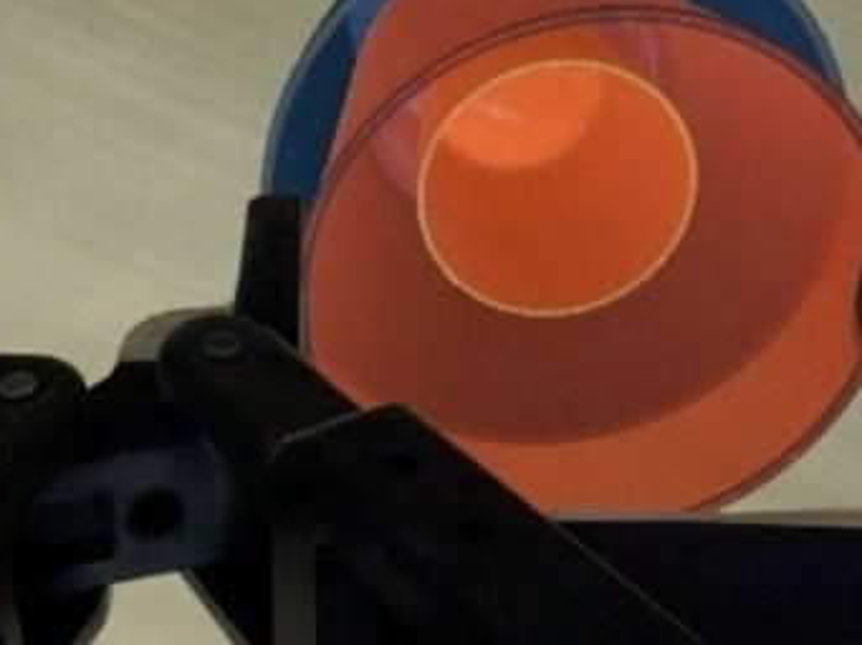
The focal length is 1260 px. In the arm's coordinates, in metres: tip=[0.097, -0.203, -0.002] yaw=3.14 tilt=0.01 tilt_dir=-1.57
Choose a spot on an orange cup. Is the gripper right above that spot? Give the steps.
Orange cup: pixel (537, 155)
Spot straight below the gripper: (512, 85)
Error right in the picture: about 0.005 m
Error up in the picture: about -0.013 m
Picture right, in the arm's axes = (cos(yaw), sin(yaw)) = (cos(3.14), sin(3.14)) = (-1.000, 0.002)
Picture up, in the arm's axes = (-sin(yaw), cos(yaw)) = (-0.002, -1.000)
Move = error right * picture right + error up * picture up = 0.005 * (-1.000, 0.002) + (-0.013) * (-0.002, -1.000) = (-0.005, 0.013) m
Target = tip + move = (0.097, -0.203) + (-0.005, 0.013) = (0.092, -0.190) m
Length of the move = sqrt((-0.005)^2 + 0.013^2) = 0.014 m
Lined up (within 0.02 m)? 0.014 < 0.02, so yes
